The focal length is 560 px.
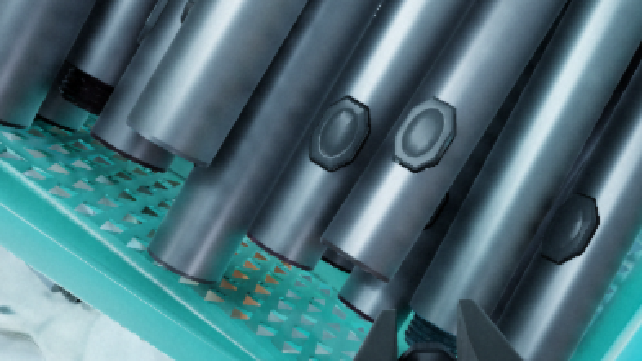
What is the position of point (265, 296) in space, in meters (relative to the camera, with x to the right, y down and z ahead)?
(-0.021, 0.046, 0.223)

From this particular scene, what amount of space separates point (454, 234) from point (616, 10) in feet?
0.275

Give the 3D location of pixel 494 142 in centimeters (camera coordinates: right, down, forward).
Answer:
(6.0, -1.3, 18.7)

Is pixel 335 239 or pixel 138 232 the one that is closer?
pixel 335 239

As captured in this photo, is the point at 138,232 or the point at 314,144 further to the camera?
the point at 138,232

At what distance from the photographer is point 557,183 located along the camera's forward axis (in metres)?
0.168

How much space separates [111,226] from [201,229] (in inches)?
3.96

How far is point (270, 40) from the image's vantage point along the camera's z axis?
16.6 cm

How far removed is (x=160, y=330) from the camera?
0.182 meters

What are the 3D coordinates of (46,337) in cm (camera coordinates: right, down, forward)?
(-12.6, 7.3, 27.6)

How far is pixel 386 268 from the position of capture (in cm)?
16.5

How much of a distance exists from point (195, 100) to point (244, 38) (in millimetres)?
22

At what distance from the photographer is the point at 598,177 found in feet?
0.545

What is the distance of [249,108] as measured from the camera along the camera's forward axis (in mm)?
181

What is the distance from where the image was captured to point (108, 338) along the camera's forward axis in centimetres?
26.9

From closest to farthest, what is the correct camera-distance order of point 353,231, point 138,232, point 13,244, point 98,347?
point 353,231
point 13,244
point 138,232
point 98,347

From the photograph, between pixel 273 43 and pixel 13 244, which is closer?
pixel 273 43

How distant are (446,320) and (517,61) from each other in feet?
0.275

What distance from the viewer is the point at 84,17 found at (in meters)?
0.189

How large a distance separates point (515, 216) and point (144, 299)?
11.9 centimetres

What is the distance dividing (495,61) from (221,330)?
123 mm

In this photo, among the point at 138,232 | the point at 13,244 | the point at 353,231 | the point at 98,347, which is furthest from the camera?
the point at 98,347

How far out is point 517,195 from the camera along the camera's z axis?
0.543ft
